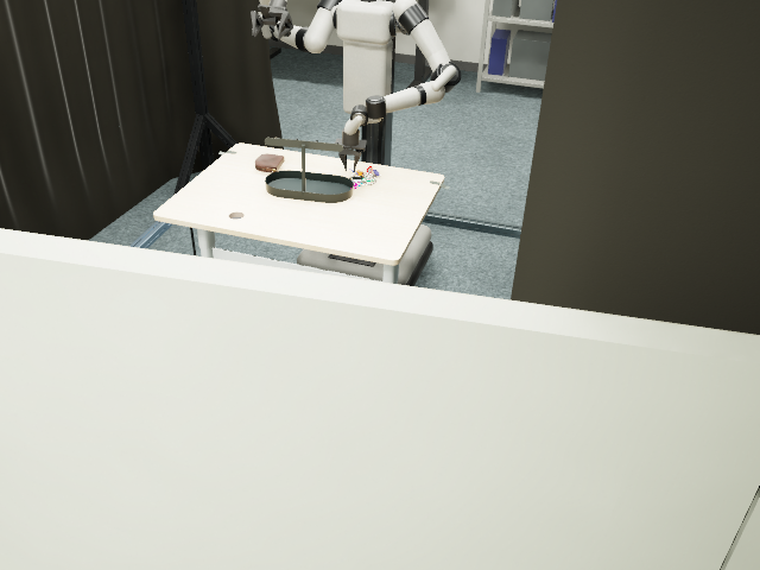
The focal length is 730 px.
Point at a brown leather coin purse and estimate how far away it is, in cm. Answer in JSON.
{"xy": [272, 159], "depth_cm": 254.5}
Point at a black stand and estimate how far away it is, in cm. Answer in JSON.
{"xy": [299, 189], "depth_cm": 242.0}
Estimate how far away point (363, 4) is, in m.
2.517
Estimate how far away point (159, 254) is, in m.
0.908
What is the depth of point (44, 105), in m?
3.082
